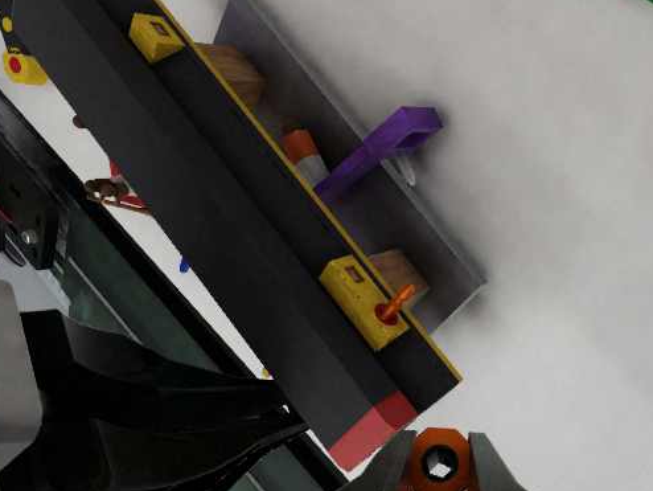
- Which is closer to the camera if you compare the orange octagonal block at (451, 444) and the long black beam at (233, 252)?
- the orange octagonal block
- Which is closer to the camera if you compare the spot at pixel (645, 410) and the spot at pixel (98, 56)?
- the spot at pixel (645, 410)
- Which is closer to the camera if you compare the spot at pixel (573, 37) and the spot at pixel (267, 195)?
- the spot at pixel (573, 37)
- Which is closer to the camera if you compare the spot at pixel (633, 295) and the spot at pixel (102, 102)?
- the spot at pixel (633, 295)
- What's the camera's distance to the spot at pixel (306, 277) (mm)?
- 223 millimetres
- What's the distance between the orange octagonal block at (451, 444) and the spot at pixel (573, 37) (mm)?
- 166 millimetres
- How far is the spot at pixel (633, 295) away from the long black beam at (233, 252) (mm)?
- 163 millimetres
